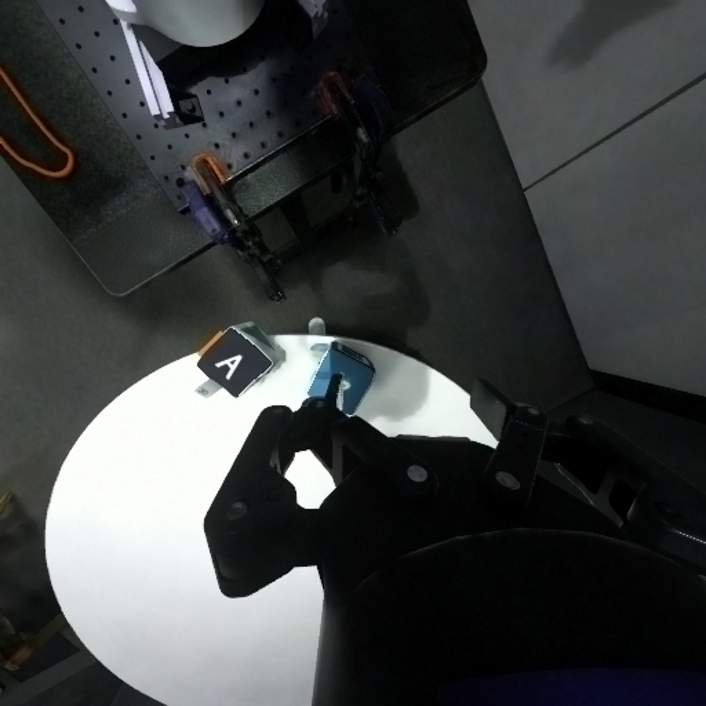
estimated depth of the block located at 253,355: 319 mm
range to point 39,145: 287 mm
distance camera to point 210,287: 1065 mm
lens-to-point 687,62 distance: 548 mm
point 694,337 vs point 328,43 closest: point 328,43
measured depth of point 123,425: 406 mm
